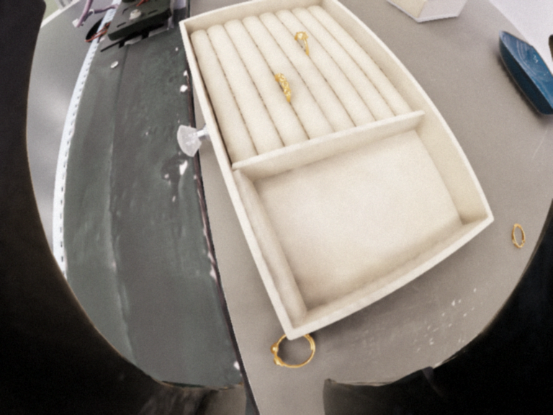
What's the additional depth of the beige jewelry box at (x=445, y=6) compared with the gold ring at (x=280, y=362)?
A) 346 millimeters
B) 204 millimeters
C) 121 millimeters
D) 71 millimeters
D) 71 millimeters
If I'm looking through this camera, how far away is the beige jewelry tray at (x=299, y=167)?
A) 135 millimeters
B) 196 millimeters
C) 414 millimeters
D) 285 millimeters
A) 135 millimeters
How far away from the viewer does the blue container at (x=511, y=69) sit?
A) 87 millimeters
B) 163 millimeters
C) 25 millimeters
D) 46 millimeters
B) 163 millimeters
Point (x=153, y=282) is less than 300 millimeters from camera, true?
A) No
B) Yes
B) Yes
Point (x=31, y=227) or point (x=124, y=126), which one's closer?
A) point (x=31, y=227)
B) point (x=124, y=126)
A) point (x=31, y=227)
Where along the depth axis is point (x=389, y=52), counting from the camera?
A) 129 millimeters
B) 200 millimeters
A) 129 millimeters
Point (x=548, y=202): less than 80 millimeters from camera?
A) No
B) Yes
A) No
